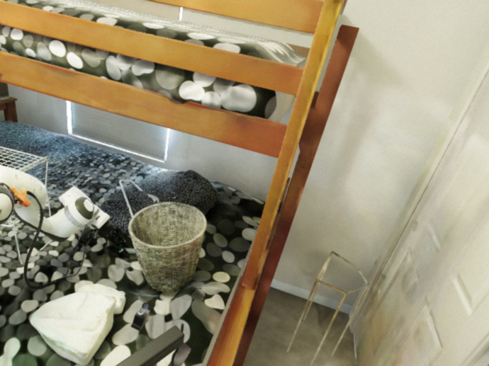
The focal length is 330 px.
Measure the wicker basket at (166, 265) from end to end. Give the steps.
True size: about 34.1 cm
Edge pixels: (152, 287), (173, 201)
Size in pixels = sqrt((173 - 152)^2 + (287 - 201)^2) = 89 px
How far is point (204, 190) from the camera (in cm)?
177.6
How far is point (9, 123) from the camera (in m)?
2.397
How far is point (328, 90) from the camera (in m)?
1.117
